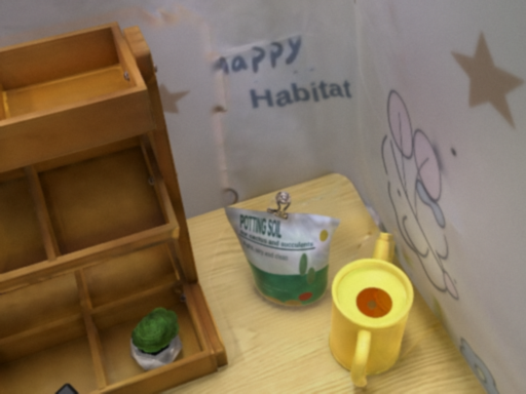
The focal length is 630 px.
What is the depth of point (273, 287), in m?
0.827
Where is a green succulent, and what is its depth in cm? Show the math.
Location: (148, 349)
Opposite edges: (130, 342), (177, 335)
Span in pixels = √((177 - 130)² + (342 - 335)²) = 48 px
Actual span ≈ 5.9 cm
Depth = focal length · actual span / span in pixels = 630 · 5.9 / 48 = 77.4 cm
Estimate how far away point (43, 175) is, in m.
0.727
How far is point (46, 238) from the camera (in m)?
0.662
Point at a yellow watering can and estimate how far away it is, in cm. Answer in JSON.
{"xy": [358, 323], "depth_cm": 70.7}
